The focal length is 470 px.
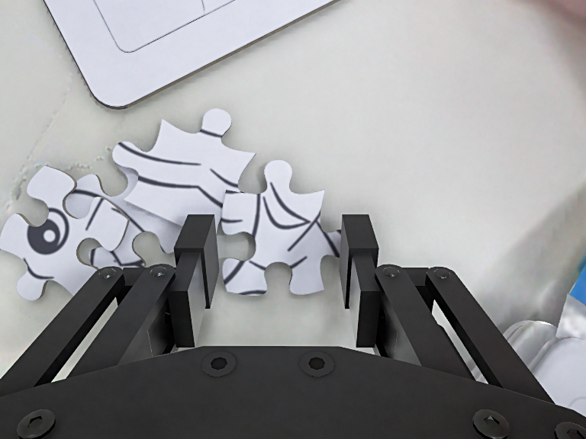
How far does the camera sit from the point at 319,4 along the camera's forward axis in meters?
0.130

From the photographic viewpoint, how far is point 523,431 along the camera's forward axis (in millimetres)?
62

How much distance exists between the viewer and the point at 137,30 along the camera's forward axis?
0.427 feet

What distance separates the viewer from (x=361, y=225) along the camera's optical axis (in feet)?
0.385

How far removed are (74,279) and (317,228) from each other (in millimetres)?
70

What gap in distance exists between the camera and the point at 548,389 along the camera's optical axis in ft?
0.406

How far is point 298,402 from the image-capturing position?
0.216ft

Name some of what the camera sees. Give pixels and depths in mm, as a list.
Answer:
- white jigsaw tile [281,209]: 132 mm

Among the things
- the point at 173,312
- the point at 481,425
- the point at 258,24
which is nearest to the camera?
the point at 481,425

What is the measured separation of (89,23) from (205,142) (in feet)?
0.149

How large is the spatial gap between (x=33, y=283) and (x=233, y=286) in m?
0.057

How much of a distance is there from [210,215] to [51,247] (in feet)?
0.159

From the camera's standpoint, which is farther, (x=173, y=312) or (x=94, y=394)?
(x=173, y=312)

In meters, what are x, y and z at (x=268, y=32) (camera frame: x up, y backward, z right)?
(0.052, -0.131, -0.007)

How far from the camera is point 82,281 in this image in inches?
5.23

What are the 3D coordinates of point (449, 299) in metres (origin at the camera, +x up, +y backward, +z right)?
(-0.015, -0.091, 0.030)

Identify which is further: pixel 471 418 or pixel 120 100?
pixel 120 100

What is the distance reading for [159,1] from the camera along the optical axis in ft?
0.426
